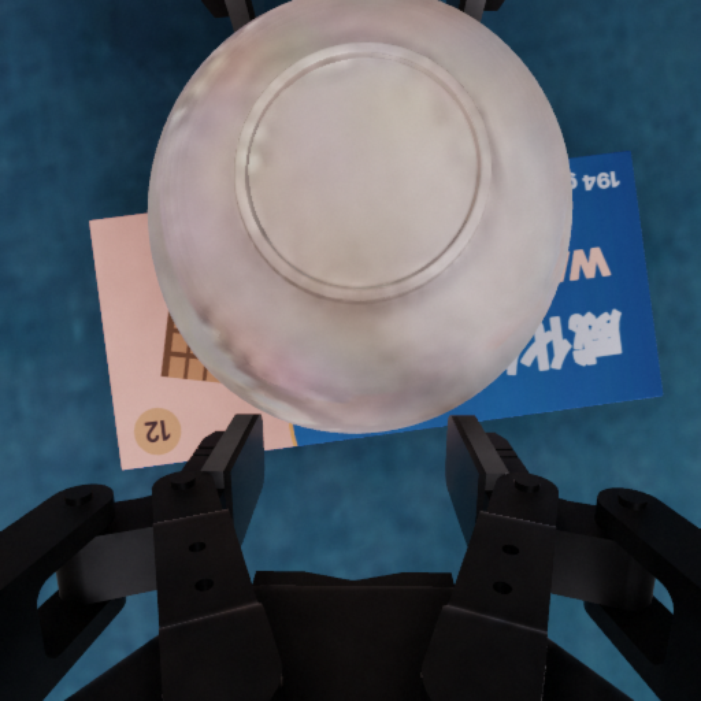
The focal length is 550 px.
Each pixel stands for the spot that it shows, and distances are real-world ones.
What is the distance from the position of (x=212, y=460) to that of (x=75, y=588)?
35mm

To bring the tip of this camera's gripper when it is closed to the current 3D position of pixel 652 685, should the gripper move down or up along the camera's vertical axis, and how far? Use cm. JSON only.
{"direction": "down", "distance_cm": 2.8}

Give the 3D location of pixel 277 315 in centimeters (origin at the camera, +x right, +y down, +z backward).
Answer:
(-1.4, -0.7, -10.8)

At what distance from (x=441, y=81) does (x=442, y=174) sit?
0.017 metres

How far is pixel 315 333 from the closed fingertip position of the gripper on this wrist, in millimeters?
55

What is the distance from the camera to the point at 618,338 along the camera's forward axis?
0.695 ft

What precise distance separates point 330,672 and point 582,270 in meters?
0.186

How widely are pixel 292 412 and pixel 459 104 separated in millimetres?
75

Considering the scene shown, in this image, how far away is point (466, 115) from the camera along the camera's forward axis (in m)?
0.103

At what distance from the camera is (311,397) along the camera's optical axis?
11.9 centimetres

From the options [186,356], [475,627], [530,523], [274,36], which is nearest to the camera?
[475,627]

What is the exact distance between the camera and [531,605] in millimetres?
70

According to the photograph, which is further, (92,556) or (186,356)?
(186,356)

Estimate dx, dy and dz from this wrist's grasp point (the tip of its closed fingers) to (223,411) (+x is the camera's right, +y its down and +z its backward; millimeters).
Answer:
(-50, -5, -58)

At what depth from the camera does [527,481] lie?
10.8 cm

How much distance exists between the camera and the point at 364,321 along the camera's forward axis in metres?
0.107

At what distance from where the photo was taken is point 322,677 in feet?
0.217

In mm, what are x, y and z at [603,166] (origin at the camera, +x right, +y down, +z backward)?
(99, -72, -213)

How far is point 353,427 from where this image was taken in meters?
0.136

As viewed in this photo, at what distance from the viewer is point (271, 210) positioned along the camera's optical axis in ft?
0.340

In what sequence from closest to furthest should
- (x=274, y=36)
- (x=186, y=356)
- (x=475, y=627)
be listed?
1. (x=475, y=627)
2. (x=274, y=36)
3. (x=186, y=356)

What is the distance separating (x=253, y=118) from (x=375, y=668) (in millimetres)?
92

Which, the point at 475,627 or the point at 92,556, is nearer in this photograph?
the point at 475,627

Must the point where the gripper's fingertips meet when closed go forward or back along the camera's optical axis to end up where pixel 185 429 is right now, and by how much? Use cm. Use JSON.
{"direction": "forward", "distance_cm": 5.8}

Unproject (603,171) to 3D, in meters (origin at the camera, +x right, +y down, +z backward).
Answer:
(0.099, -0.070, -0.213)

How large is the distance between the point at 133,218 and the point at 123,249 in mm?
13
